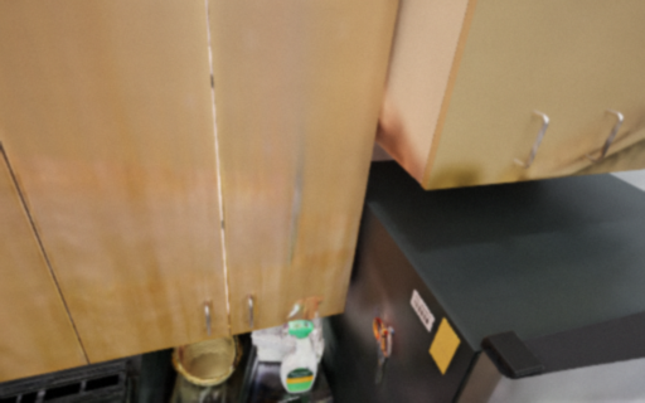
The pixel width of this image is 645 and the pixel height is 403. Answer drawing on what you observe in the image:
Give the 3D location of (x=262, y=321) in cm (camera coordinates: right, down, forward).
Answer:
(-16.8, 33.8, 103.1)

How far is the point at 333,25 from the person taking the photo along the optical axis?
0.667 meters

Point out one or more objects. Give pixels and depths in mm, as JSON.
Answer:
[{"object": "white spray bottle", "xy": [299, 368], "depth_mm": 1032}, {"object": "cabinet door", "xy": [287, 93], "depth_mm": 707}, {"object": "scissors", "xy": [382, 350], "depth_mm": 890}, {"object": "white package", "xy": [277, 357], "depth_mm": 1159}, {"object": "stove grate", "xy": [108, 389], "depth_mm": 1256}]

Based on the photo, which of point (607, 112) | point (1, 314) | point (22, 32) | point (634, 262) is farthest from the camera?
point (634, 262)

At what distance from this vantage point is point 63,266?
0.751 m

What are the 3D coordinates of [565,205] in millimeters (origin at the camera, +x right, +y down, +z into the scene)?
(675, 12, 1020)

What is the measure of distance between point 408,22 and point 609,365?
2.183 ft

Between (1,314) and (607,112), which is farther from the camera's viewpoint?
(1,314)

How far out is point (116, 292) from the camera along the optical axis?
0.826 meters

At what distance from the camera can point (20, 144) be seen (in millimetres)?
610

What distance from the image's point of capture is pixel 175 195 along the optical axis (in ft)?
2.449

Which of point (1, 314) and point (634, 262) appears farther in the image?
point (634, 262)

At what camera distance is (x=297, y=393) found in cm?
109.3

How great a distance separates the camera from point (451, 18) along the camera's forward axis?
569 mm

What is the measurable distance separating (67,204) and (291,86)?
0.477m

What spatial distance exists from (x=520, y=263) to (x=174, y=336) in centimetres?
85.7

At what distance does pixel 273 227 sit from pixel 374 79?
39.9 centimetres

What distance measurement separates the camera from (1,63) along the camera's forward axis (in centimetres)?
54.6
